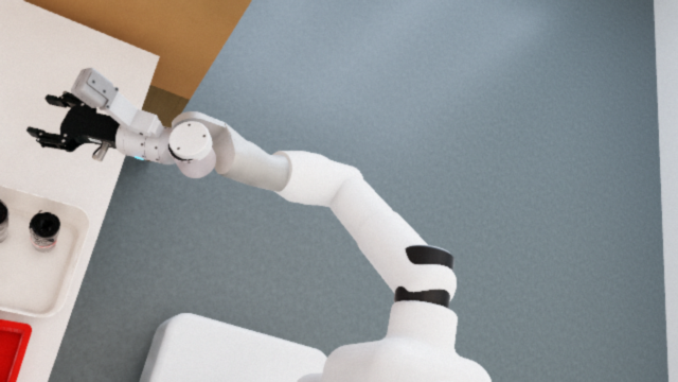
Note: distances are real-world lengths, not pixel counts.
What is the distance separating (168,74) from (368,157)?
1.128 meters

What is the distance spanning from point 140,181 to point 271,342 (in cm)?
69.6

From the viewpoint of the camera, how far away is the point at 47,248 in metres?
1.015

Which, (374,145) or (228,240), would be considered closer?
(228,240)

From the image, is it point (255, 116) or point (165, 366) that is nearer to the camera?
point (165, 366)

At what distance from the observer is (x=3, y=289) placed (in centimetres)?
101.9

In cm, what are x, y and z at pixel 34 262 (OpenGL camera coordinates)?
(-55.7, -13.1, -105.3)

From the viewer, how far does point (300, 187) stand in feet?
3.253

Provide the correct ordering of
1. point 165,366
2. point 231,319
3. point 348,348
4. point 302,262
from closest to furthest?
1. point 348,348
2. point 165,366
3. point 231,319
4. point 302,262

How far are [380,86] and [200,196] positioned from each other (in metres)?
0.960

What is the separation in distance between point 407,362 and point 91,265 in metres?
1.335

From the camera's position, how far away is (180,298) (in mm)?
1884

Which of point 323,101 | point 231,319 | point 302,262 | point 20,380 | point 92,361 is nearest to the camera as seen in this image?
point 20,380

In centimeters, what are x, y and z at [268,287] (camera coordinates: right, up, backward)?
(-24.9, -33.9, -203.5)

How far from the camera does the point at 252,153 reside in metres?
0.922

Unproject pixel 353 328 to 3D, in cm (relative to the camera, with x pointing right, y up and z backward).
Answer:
(5.3, -51.2, -214.8)

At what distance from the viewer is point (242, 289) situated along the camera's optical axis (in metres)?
1.988

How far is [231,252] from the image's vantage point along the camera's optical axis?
2.004 metres

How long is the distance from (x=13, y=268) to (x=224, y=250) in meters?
0.979

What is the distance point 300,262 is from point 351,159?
488 mm

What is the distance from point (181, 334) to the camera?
1.611 m

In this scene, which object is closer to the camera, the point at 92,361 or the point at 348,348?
the point at 348,348

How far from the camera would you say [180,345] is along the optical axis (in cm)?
160.2
